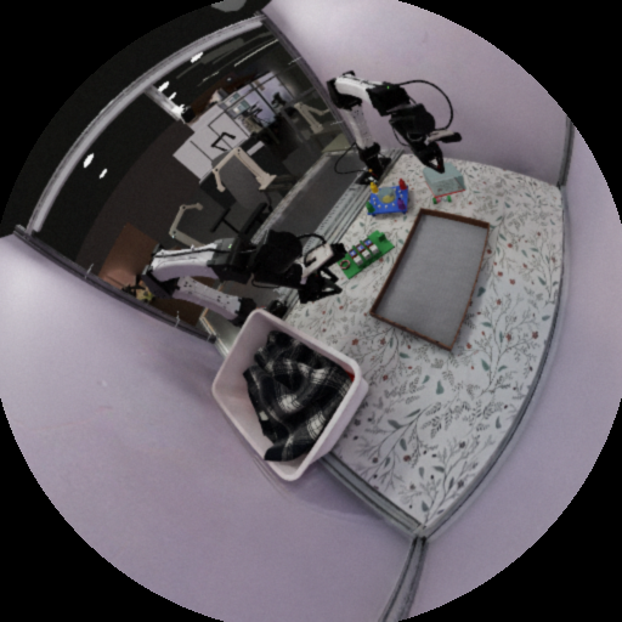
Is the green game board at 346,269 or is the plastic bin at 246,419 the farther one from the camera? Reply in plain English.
It's the green game board.
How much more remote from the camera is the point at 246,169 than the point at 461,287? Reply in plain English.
77.4 cm, approximately.
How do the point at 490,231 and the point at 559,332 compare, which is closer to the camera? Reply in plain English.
I'd say the point at 559,332.
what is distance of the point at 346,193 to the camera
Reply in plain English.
Looks like 84.5 cm.
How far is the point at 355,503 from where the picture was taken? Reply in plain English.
About 39.7 cm.
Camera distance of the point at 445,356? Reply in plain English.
43.9 cm.
